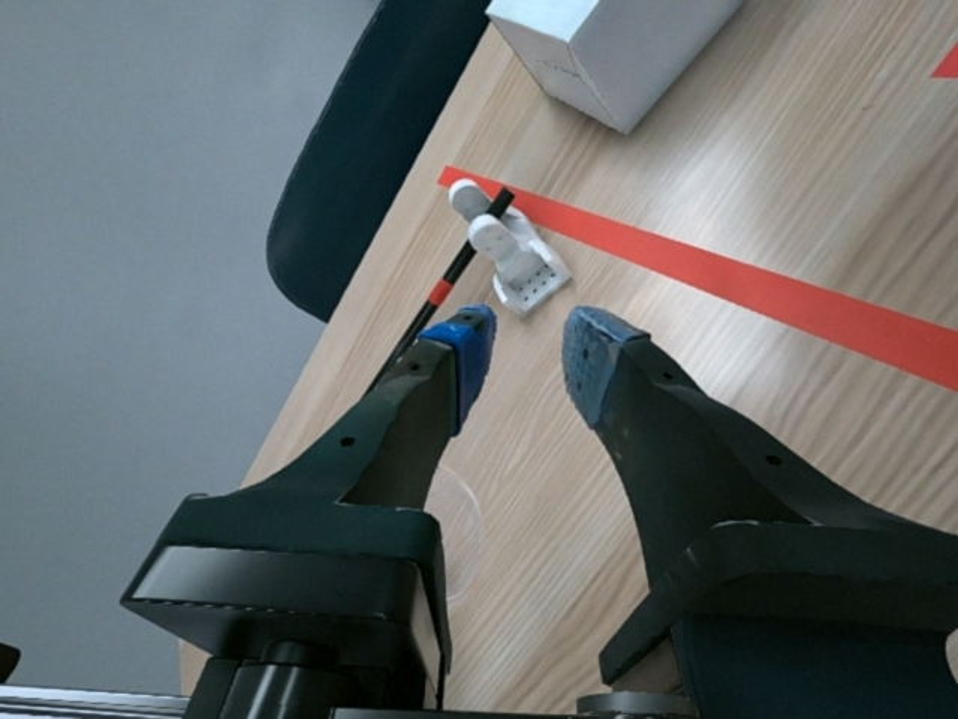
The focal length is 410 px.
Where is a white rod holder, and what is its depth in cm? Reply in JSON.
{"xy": [515, 279], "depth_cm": 28.6}
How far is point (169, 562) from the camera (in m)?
0.04
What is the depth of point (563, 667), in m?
0.21
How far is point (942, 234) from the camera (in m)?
0.16
